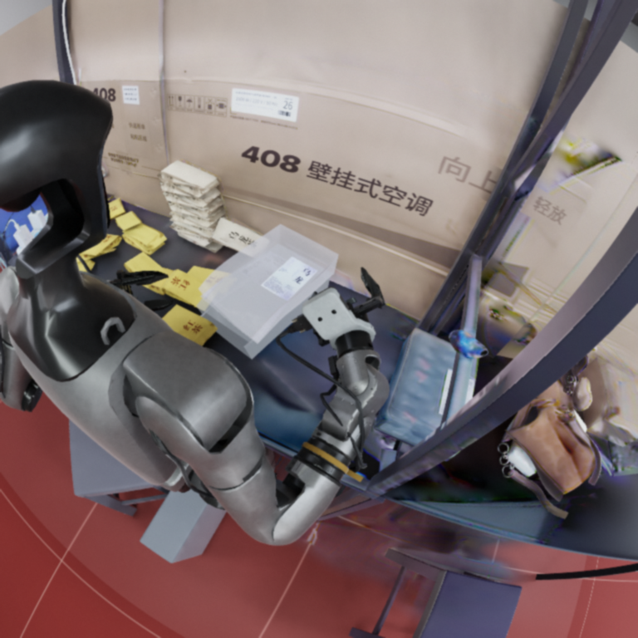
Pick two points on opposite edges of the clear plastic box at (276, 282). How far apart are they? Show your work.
Physical span ~ 15.3 cm
Edge pixels: (244, 247), (297, 305)
Apparent span = sqrt((297 - 244)**2 + (305 - 247)**2) = 79 px
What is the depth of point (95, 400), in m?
0.200
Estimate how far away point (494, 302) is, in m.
0.601
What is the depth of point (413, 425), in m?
0.511
